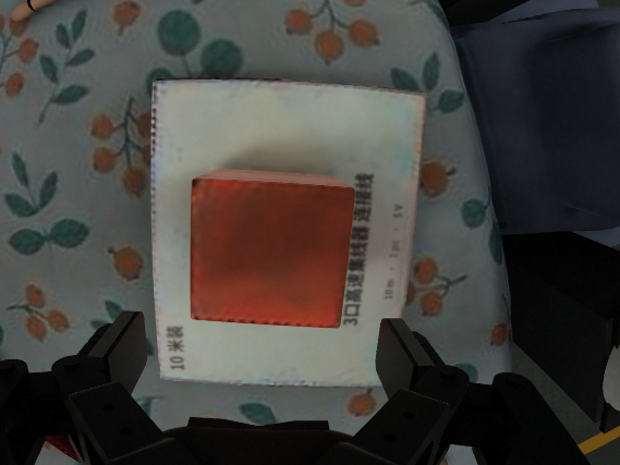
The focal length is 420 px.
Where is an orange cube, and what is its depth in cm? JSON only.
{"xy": [259, 272], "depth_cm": 19.2}
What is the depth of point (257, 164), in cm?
24.4
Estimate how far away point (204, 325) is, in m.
0.272
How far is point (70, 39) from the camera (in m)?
0.262
